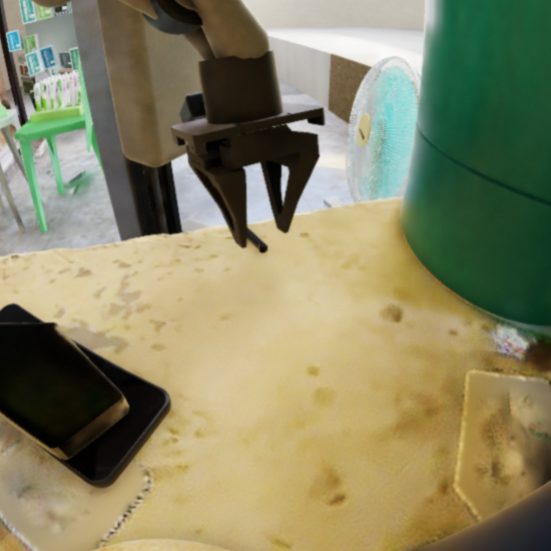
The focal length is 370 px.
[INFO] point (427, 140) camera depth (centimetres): 27.9
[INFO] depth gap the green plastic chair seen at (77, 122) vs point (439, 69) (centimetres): 82.3
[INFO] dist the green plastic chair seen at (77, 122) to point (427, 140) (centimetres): 118.8
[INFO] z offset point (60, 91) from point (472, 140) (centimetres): 84.0
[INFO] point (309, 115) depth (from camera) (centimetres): 24.1
